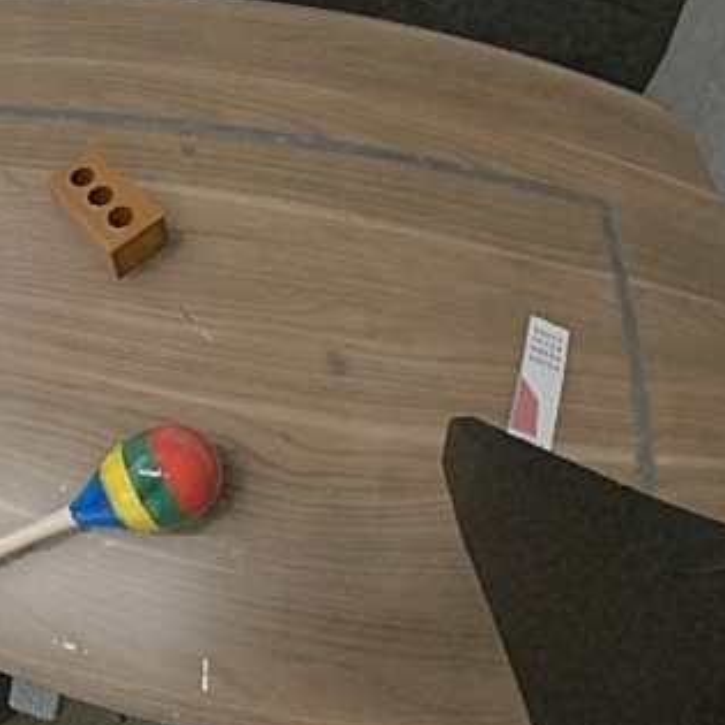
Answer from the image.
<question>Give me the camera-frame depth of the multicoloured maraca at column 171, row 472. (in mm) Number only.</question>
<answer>266</answer>
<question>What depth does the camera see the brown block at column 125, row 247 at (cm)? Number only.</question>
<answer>34.0</answer>
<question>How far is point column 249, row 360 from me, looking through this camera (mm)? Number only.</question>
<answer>364</answer>
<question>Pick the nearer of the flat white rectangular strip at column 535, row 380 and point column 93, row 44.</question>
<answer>flat white rectangular strip at column 535, row 380</answer>
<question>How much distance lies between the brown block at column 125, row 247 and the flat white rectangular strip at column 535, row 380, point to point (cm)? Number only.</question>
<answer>32.2</answer>
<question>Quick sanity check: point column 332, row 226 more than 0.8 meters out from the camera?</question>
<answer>no</answer>
